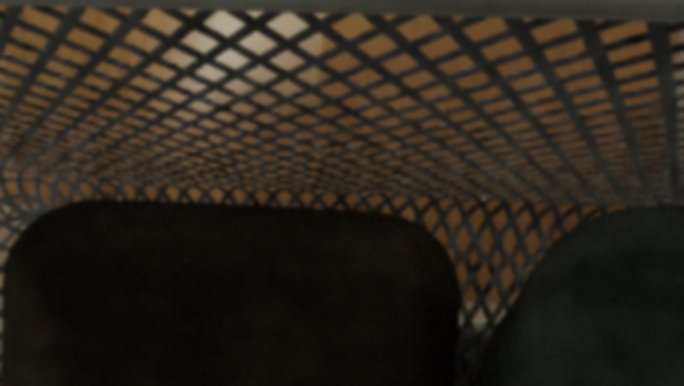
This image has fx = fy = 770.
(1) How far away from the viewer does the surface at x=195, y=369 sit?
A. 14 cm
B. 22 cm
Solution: A.
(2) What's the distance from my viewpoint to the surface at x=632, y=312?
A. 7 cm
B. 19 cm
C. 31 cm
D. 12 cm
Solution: D.
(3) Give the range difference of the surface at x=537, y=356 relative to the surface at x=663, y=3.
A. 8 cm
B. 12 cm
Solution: A.
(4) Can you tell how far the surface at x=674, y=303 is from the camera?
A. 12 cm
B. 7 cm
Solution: A.
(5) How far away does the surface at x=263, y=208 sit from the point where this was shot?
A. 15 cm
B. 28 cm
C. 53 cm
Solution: A.
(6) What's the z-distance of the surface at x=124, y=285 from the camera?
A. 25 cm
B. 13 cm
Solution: B.
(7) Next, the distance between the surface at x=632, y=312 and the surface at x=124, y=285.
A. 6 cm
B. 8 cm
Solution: B.
